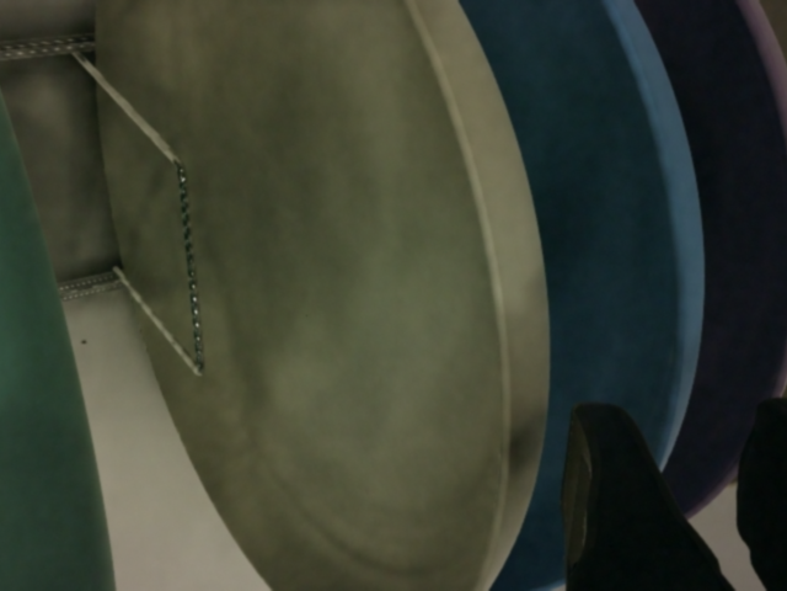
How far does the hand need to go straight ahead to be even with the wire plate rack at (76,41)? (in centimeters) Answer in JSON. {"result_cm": 15.1}
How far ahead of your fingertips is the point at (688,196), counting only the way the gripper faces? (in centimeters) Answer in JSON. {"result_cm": 2.2}
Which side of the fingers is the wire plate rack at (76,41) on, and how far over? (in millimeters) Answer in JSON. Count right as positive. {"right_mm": -147}
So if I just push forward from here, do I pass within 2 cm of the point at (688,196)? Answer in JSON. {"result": false}
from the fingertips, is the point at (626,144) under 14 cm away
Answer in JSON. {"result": true}
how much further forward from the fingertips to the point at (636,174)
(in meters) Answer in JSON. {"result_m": 0.053}
